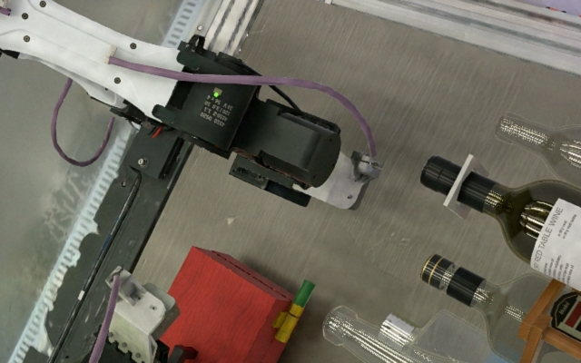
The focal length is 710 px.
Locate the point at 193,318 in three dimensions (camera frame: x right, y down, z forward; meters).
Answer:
(-0.114, 0.161, 0.835)

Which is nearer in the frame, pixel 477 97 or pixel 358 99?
pixel 477 97

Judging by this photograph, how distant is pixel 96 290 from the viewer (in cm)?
104.4

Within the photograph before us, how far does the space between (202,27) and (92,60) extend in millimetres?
469

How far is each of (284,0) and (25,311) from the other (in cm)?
61.2

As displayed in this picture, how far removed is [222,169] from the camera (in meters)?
0.996

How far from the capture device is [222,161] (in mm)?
999

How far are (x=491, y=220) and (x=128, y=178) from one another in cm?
53.5

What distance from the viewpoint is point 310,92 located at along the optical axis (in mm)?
961

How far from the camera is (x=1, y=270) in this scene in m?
1.135

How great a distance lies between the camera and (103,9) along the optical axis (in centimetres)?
116.8

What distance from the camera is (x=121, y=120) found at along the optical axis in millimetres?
1095

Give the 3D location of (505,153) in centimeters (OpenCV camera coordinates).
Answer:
(24.9, -3.2, 82.6)

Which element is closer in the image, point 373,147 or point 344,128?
point 373,147

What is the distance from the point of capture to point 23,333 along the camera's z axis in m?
1.084

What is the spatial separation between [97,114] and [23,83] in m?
0.190

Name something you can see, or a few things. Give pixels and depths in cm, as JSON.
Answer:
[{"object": "white name tag", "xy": [466, 170], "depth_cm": 59.4}, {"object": "wooden wine rack", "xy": [536, 319], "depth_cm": 55.0}, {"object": "dark green wine bottle", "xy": [543, 234], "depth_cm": 54.4}, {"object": "red case", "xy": [297, 311], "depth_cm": 82.3}]

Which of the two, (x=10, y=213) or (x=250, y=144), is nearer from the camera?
(x=250, y=144)
